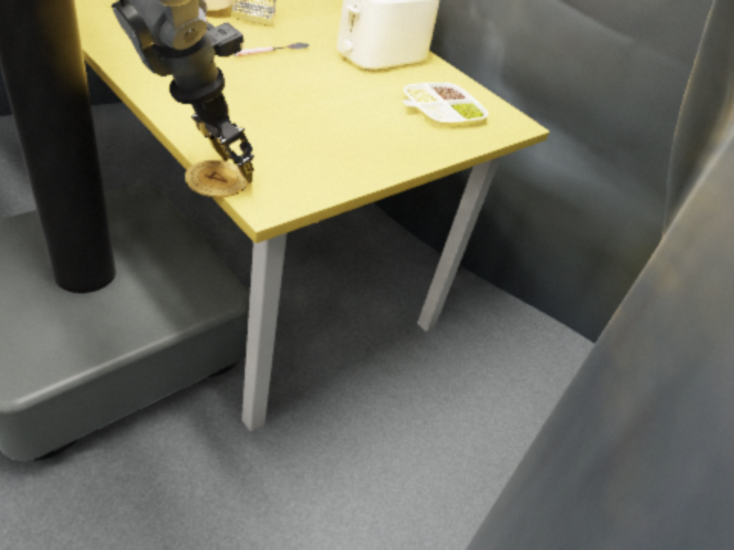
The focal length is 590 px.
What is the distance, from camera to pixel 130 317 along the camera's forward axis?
139.0 centimetres

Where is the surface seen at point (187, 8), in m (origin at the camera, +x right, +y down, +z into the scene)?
(-0.212, -0.317, 0.722)

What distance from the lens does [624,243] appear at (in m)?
1.718

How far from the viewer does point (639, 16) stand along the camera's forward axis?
1.294m

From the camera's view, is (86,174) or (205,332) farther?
(205,332)

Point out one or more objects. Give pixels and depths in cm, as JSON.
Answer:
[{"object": "white divided tray", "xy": [441, 84], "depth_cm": 140.8}, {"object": "round cork coaster", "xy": [219, 173], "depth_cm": 101.7}, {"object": "metal wire basket", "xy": [245, 12], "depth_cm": 146.0}]

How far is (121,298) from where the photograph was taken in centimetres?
142.4

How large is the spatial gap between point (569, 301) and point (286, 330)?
93.6 cm

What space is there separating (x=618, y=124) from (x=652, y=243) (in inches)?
15.52

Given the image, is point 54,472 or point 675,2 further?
point 54,472

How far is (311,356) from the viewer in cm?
172.2

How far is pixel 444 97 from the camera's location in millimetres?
1369

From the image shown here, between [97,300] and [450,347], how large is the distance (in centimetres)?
99.2

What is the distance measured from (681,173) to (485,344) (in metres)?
0.877

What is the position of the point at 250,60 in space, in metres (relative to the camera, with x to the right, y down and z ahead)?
(-0.258, -0.478, 1.341)

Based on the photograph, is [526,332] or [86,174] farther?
[526,332]

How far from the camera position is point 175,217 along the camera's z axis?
165.6 centimetres

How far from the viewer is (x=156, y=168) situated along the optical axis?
2216mm
